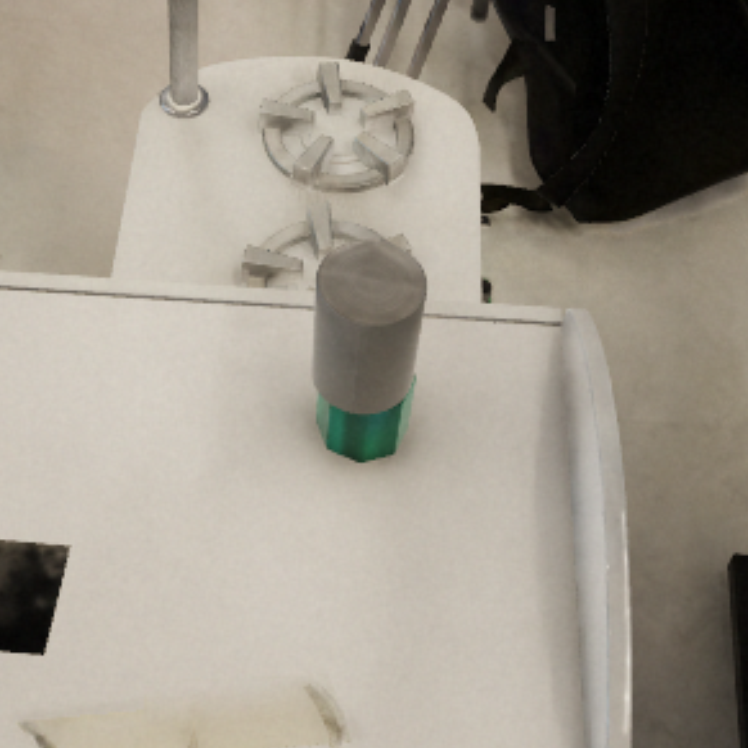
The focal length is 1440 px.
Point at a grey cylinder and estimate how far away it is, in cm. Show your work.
Pixel: (350, 368)
Edges: (364, 413), (372, 239)
Apparent span = √((372 - 364)² + (413 - 239)²) = 174 px
Physical span ≈ 7.3 cm
Distance from the camera = focal length · physical span / apparent span = 1440 · 7.3 / 174 = 60.4 cm
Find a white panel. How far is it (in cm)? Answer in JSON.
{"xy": [595, 499], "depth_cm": 58.1}
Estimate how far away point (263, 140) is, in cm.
126.1
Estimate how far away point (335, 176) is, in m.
1.24
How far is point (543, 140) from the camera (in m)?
1.84
